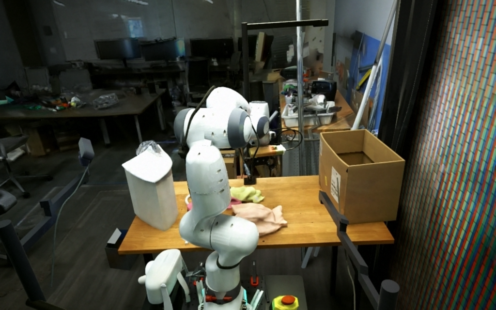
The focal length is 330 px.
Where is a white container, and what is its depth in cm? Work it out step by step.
Location: (148, 162)
Endpoints: (141, 143), (165, 231)
Size in the image = √((165 - 141)² + (231 - 143)²) = 91 px
True size ≈ 45.6 cm
Depth = focal length × true size / size in the image = 330 × 45.6 / 91 = 165.4 cm
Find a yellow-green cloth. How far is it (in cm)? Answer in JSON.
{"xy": [240, 191], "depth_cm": 175.5}
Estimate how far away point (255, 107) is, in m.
1.281
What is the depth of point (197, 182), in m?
0.839
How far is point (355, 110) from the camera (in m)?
2.948
